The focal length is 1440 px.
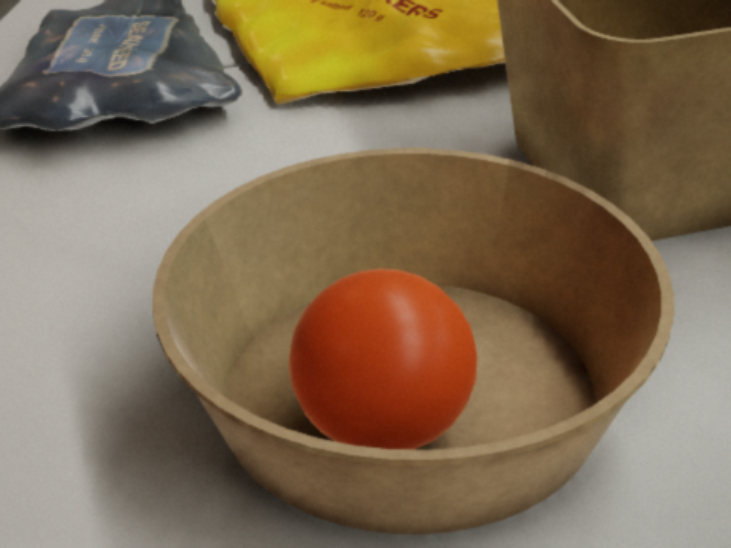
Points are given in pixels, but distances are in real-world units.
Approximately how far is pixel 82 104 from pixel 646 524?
276 mm

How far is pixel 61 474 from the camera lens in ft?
1.35

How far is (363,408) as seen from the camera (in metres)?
0.39

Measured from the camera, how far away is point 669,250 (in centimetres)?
49.8

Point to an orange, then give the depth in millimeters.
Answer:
[393, 391], 385 millimeters

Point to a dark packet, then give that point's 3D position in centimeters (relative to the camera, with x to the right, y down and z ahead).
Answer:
(76, 64), at (-11.6, -8.4, 57.6)

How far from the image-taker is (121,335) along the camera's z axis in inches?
18.23

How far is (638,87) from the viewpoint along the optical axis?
44.9 centimetres

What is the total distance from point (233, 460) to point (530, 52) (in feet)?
0.60

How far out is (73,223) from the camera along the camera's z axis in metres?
0.52

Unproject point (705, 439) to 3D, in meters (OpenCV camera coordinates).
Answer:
(0.099, 0.048, 0.420)

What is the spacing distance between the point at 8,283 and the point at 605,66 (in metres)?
0.21

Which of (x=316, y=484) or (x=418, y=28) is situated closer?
(x=316, y=484)

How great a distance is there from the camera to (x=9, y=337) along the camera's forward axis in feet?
1.52

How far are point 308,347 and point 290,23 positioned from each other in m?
0.26

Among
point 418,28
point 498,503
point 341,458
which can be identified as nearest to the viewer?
point 341,458

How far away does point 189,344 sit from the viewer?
41.4 cm

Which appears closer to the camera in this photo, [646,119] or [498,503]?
[498,503]

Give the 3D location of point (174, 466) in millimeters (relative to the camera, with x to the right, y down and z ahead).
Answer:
(-55, 55, 413)
